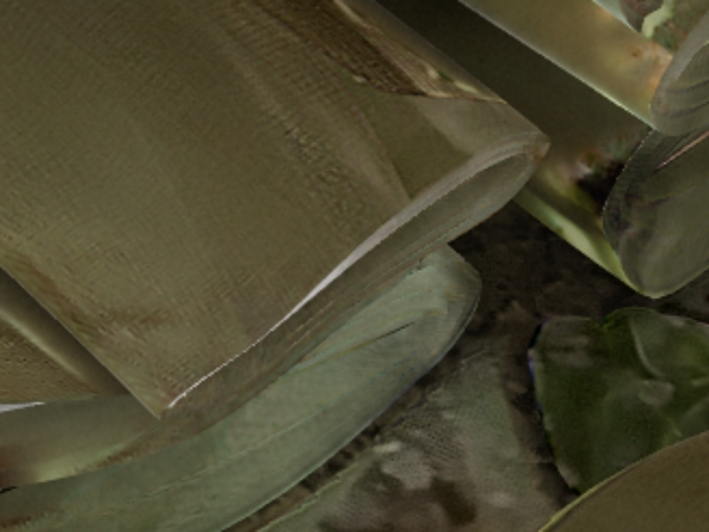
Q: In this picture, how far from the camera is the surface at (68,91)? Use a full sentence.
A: The estimated depth of the surface at (68,91) from the camera is 101.3 centimeters.
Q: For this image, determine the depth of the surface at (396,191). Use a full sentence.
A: The estimated depth of the surface at (396,191) from the camera is 101.0 centimeters.
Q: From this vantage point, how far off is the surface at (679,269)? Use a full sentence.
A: The range from the camera to the surface at (679,269) is 112.0 centimeters.
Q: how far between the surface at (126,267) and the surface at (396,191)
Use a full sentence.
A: Measured in 3D, the distance from the surface at (126,267) to the surface at (396,191) is 6.5 centimeters.
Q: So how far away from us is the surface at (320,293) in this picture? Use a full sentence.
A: The surface at (320,293) appears at a camera distance of 101.2 centimeters.
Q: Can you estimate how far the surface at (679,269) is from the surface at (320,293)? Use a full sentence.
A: In the real scene, the surface at (320,293) and the surface at (679,269) are separated by 14.0 centimeters, point to point.
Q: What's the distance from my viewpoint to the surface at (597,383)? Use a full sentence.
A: The z-distance from the camera to the surface at (597,383) is 109.8 centimeters.
